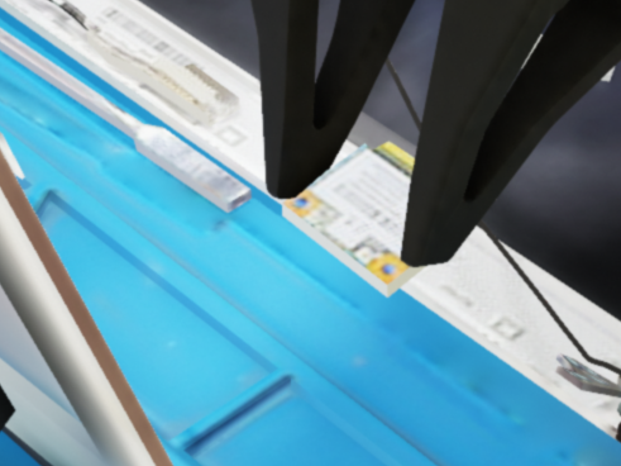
Please tell me the depth of point (601, 250) as seen from the camera. Measure in cm. Tell me briefly.
Answer:
I'd say 54.0 cm.
How much distance separates the camera from point (415, 88)? Measure in cm. Tell me briefly.
Answer:
58.3 cm or so.
Estimate the distance from the camera to point (142, 267). Measure in cm. Tell me briefly.
Answer:
Roughly 54.2 cm.
Give me the range from the camera to the metal spudger at (153, 138). Measure in cm. Tell me briefly.
Answer:
57.1 cm.
If I'm looking through this camera, how far away is point (41, 409)? Measure in cm. Tell me briefly.
Answer:
I'd estimate 46.3 cm.
distance camera point (324, 310)
Measure in cm. Tell me briefly.
Answer:
I'd say 53.1 cm.
Give the 3D distance separating point (567, 139) and point (324, 310). Measure in cm. Tell me briefly.
Answer:
About 7.9 cm.
